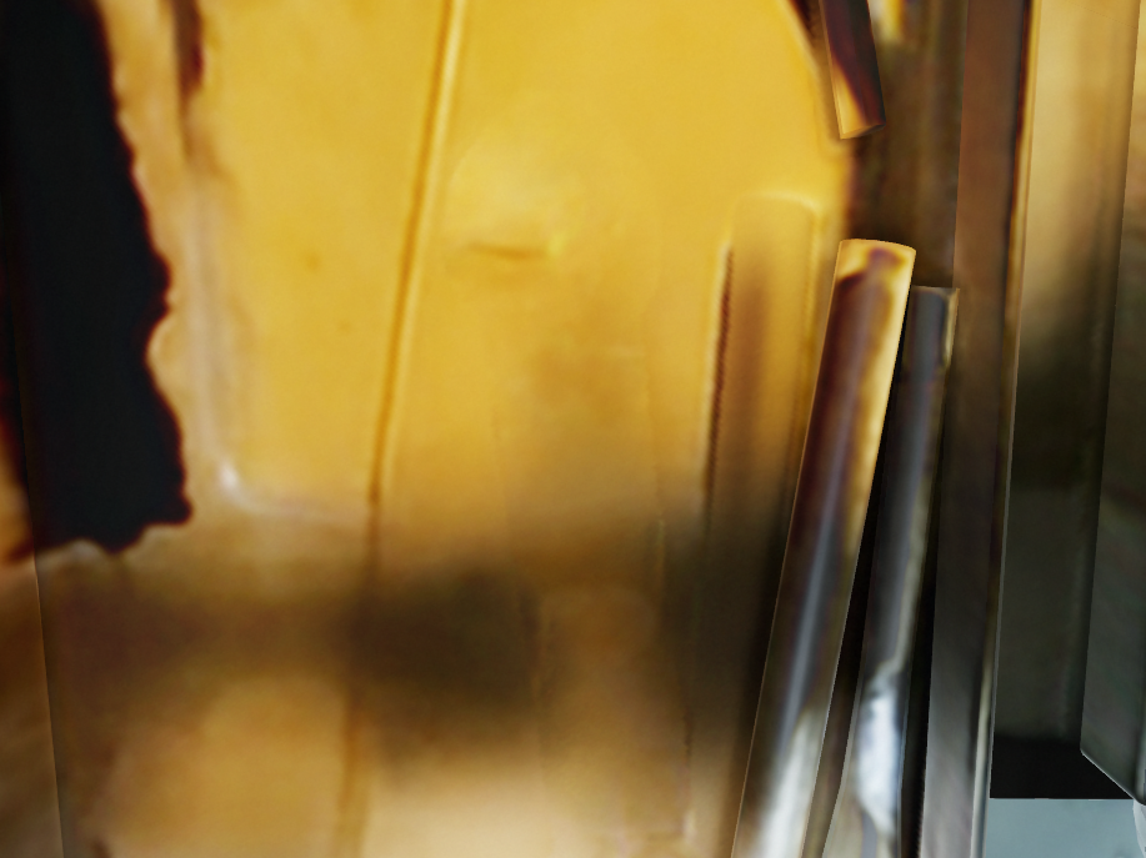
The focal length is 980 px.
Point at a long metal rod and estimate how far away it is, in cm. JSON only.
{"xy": [767, 841], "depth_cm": 17.9}
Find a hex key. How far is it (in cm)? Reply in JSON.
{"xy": [852, 41], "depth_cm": 16.1}
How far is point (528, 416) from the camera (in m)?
0.18
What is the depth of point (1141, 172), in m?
0.20
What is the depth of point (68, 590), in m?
0.18
